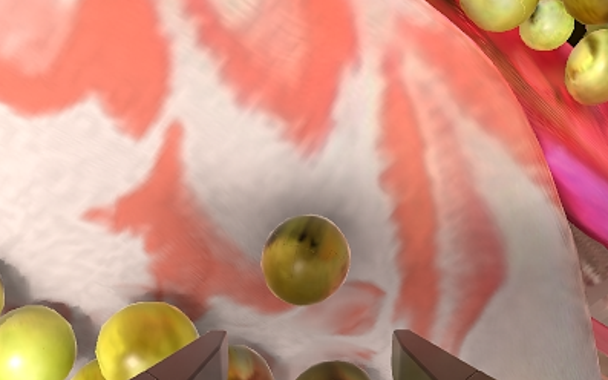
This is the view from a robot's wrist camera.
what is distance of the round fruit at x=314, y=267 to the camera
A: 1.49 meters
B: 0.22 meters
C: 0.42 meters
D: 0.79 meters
B: 0.22 meters
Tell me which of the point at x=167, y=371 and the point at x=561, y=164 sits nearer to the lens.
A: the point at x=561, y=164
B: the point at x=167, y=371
B: the point at x=167, y=371
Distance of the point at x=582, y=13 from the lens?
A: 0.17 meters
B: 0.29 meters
B: 0.29 meters
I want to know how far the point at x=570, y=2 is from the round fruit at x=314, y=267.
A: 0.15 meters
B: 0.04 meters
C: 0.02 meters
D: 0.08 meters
A: 0.15 meters
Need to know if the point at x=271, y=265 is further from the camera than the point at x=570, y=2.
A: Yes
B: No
B: No
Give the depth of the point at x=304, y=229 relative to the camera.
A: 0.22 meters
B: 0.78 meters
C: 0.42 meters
A: 0.22 meters
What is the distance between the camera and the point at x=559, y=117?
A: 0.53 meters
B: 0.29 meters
B: 0.29 meters
